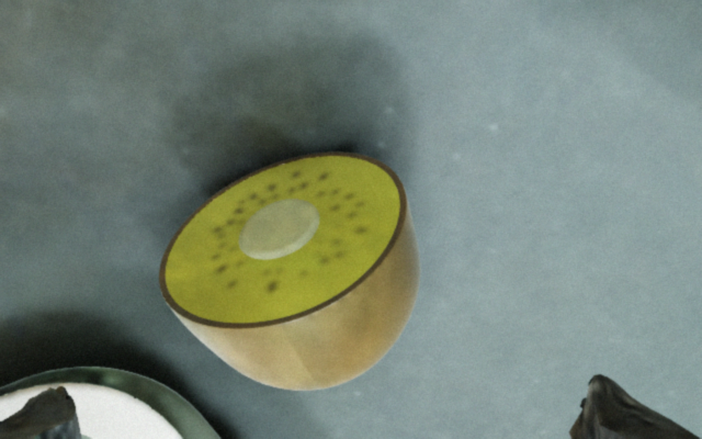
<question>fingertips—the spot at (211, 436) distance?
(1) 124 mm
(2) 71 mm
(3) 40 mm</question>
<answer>(2) 71 mm</answer>
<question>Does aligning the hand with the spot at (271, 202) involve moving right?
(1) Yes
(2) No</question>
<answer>(2) No</answer>
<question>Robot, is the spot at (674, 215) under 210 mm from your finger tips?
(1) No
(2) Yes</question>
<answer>(2) Yes</answer>
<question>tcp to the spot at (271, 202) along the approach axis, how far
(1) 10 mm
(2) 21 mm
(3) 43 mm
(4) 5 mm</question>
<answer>(3) 43 mm</answer>
